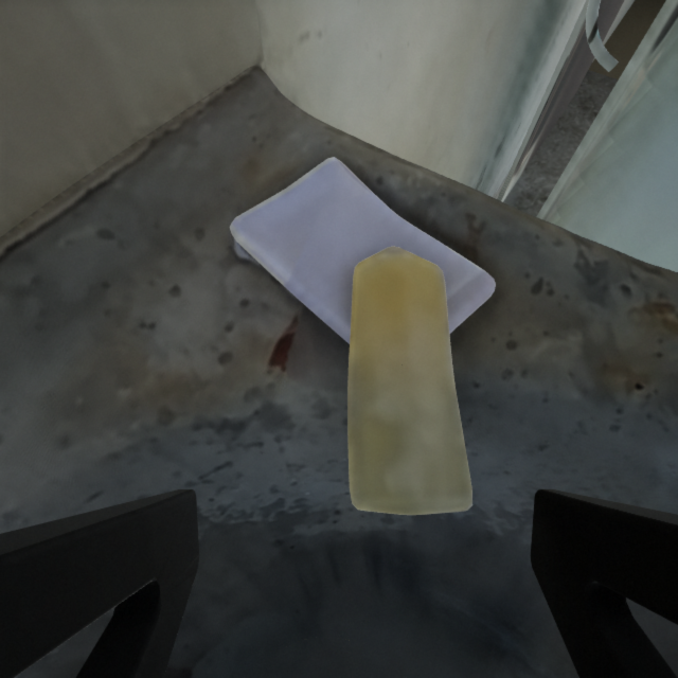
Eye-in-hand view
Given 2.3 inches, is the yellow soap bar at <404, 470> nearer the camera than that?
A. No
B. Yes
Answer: A
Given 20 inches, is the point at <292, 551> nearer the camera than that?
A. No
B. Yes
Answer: B
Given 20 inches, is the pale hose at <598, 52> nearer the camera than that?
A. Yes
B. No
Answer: B
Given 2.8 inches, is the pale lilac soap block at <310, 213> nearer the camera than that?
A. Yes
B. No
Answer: B
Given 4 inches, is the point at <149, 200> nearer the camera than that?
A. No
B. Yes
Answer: A
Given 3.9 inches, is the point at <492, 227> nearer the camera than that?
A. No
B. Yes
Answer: A
